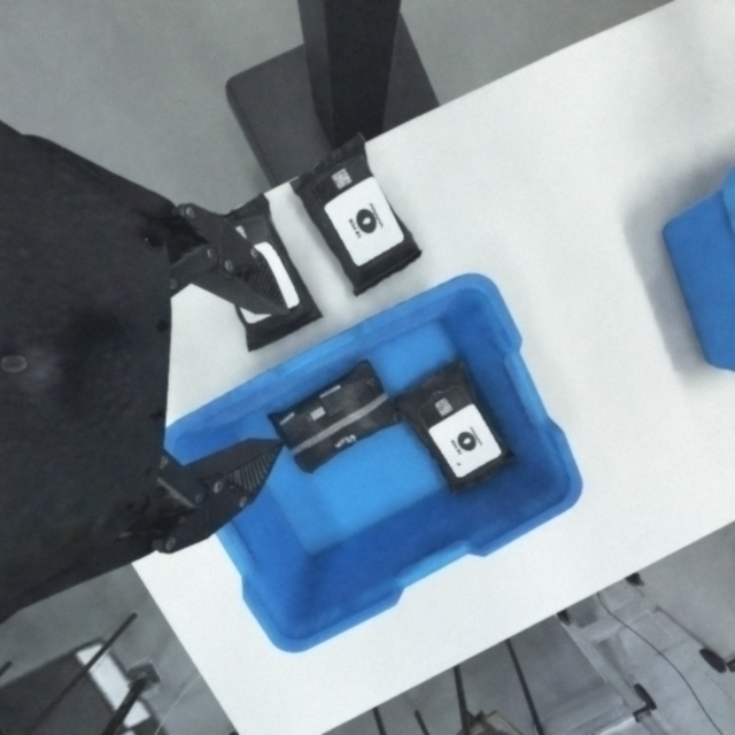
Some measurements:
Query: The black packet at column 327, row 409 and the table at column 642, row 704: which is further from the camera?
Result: the table
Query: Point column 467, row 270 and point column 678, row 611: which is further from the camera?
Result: point column 678, row 611
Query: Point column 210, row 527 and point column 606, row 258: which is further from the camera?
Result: point column 606, row 258
